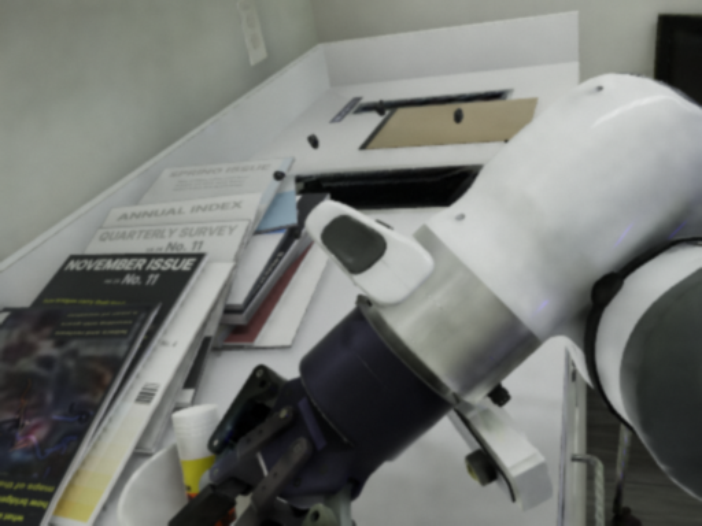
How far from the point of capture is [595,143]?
310mm

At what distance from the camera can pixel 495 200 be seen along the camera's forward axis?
32.5 centimetres

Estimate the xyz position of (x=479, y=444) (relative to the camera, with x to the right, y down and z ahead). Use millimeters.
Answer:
(72, 102, 381)

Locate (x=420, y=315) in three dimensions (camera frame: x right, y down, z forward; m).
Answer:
(0.033, 0.025, 0.319)

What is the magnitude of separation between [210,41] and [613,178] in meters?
1.003

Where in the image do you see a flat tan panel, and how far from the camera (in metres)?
(495, 128), 1.169 metres

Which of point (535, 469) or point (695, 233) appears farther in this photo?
point (535, 469)

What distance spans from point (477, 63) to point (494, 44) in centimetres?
5.5

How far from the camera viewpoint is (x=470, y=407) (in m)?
0.371

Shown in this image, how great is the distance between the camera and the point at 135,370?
0.602 m

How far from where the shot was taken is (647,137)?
1.005ft

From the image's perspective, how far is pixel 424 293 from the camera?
12.64 inches

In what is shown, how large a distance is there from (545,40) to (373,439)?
1.335 meters

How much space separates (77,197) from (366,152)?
1.653ft

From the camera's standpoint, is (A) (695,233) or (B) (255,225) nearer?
(A) (695,233)

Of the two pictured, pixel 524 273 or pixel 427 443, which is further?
pixel 427 443

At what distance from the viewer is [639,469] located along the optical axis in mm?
1551

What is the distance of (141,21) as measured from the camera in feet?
3.268
